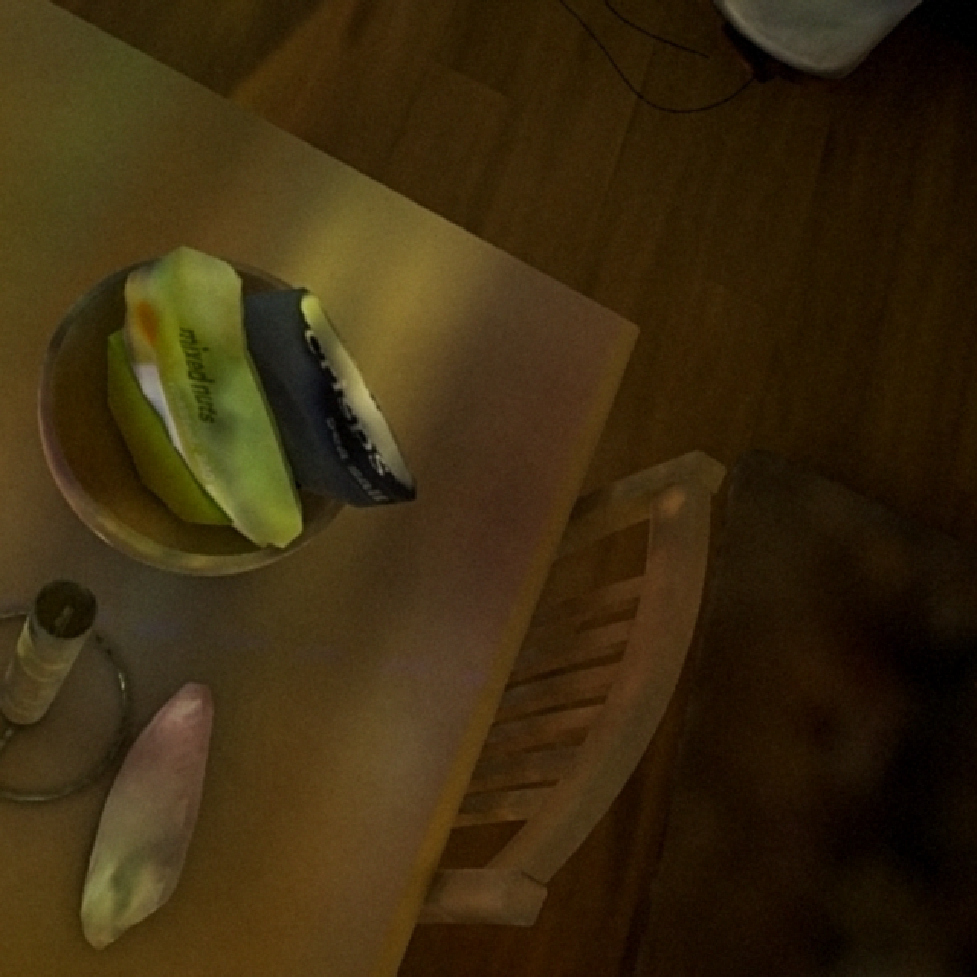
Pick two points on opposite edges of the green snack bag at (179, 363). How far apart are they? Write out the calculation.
Real size ~ 22.1 cm
Opposite edges: (153, 262), (223, 525)
Apparent size = sqrt((223 - 153)**2 + (525 - 262)**2) = 272 px
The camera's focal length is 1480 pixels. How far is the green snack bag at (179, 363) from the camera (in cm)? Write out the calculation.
Distance = focal length * real size / apparent size = 1480 * 22.1 / 272 = 120.3 cm
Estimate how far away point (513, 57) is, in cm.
255.9
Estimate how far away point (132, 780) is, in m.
1.17
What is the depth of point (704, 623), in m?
2.26
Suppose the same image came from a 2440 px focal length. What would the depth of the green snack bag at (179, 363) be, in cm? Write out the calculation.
Distance = focal length * real size / apparent size = 2440 * 22.1 / 272 = 198.2 cm
